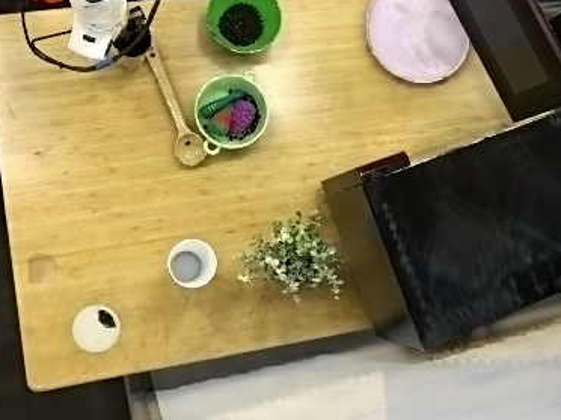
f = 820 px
**distance camera the green plant at x=299, y=252
(Unit: cm) Spell it out.**
one hundred fifty-two centimetres

**Estimate how far from the lens the white cup at x=183, y=264 is. (Unit: cm) Spell it out.**
one hundred sixty-seven centimetres

**How far is the white cup at x=183, y=264 to the green plant at x=299, y=252 in cm? Spell it out.**
twenty-eight centimetres

**the depth at the light purple plate at x=404, y=11 in cm? Spell it out.**
one hundred eighty-two centimetres

**What depth would a depth sensor at the camera report for the surface at x=355, y=70 in cm? Spell it out.**
one hundred seventy-nine centimetres

**In this picture, how far from the camera is the light green bowl at x=246, y=85 in cm? Spell it out.**
one hundred seventy-one centimetres

**Distance of the big spoon at x=192, y=158 relative to the surface at x=540, y=76 in cm? Spell it out.**
seventy-three centimetres

**Looking at this photo, what's the depth of the big spoon at x=192, y=158 in cm? Spell it out.**
one hundred sixty-nine centimetres

